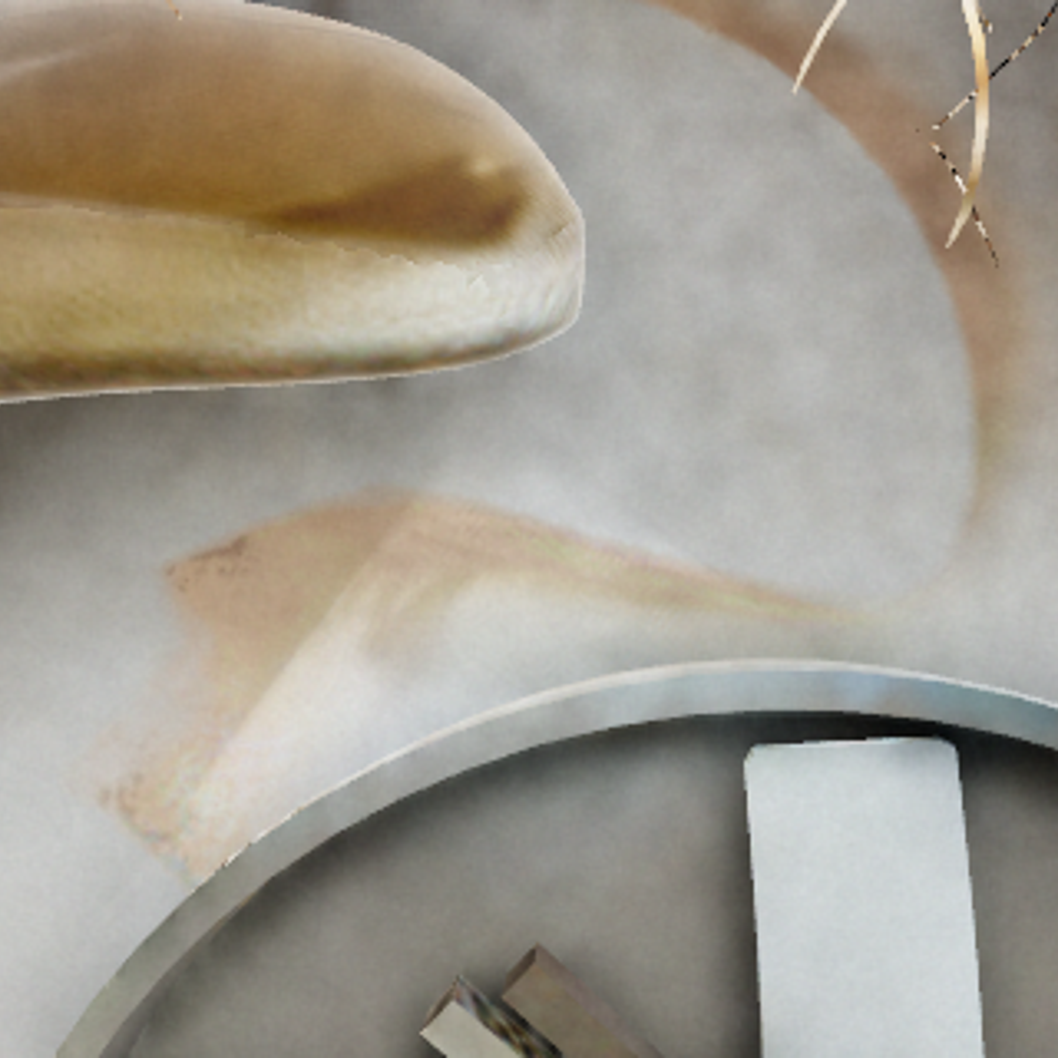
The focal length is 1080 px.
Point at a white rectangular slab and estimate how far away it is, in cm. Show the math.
Pixel: (854, 818)
Edge pixels: (754, 907), (971, 895)
Size in the image = √((971 - 754)² + (907 - 895)²) = 217 px
Actual size ≈ 3.0 cm
Distance from the camera = focal length · actual size / size in the image = 1080 · 3.0 / 217 = 14.9 cm
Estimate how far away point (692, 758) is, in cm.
15.6
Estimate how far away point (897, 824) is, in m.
0.148
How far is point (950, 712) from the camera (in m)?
0.138
